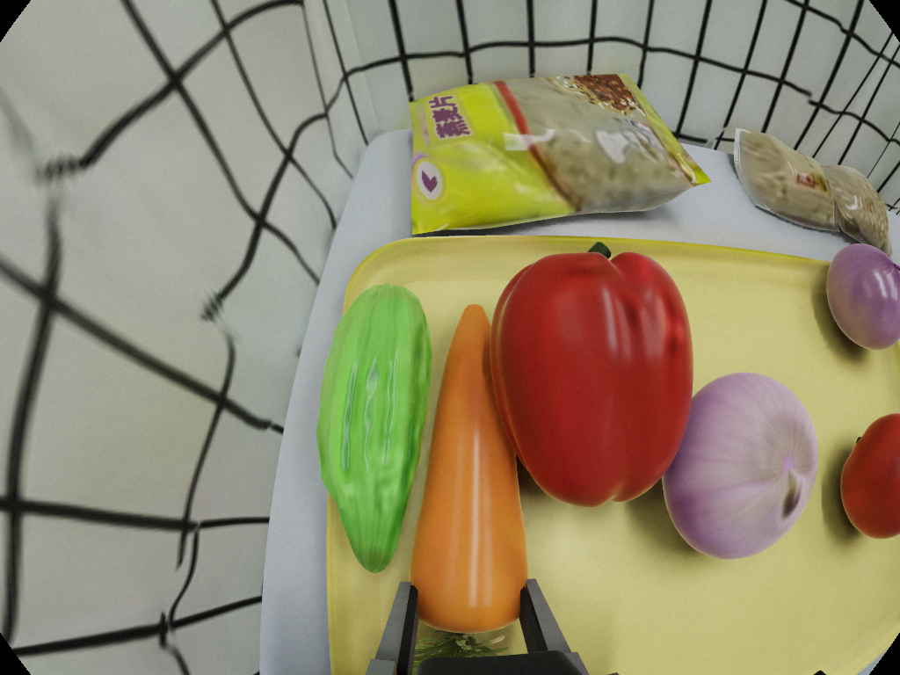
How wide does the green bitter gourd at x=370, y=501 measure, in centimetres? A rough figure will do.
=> 4 cm
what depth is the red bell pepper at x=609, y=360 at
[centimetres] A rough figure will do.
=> 10 cm
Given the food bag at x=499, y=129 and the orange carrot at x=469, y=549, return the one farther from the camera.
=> the food bag
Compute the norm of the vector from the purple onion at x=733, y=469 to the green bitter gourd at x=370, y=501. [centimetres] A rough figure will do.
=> 13 cm
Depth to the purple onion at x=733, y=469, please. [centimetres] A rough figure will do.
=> 10 cm
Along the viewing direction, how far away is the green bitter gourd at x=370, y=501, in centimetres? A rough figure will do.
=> 12 cm
